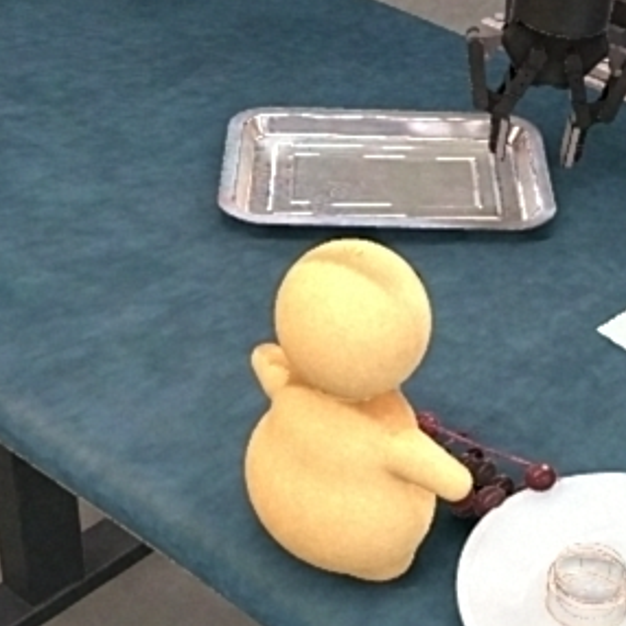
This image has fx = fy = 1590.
1. I'm wondering how far the metal tray near [388, 156] is from the small clear jar near [603, 618]. (Unit: inches)
21.5
2. Is the small clear jar near [603, 618] nearer than 70 inches to the camera or not? Return a boolean.
True
3. For this image, is the camera closer to the yellow plush toy near [333, 465] or not, when compared with the metal tray near [388, 156]? Return a boolean.
True
4. I'd like to know the distance between the yellow plush toy near [333, 465] and the spot at [406, 331]. (Unit: inches)
3.5
5. Tell me how far into the scene the spot at [592, 298] sits, measured from the camera. (Unit: inches)
45.4
6. How far is the spot at [375, 495] from me, looking through this camera? (Unit: inches)
34.1
7. Which one is farther, camera-wise: the spot at [259, 215] or the spot at [576, 421]?
spot at [259, 215]
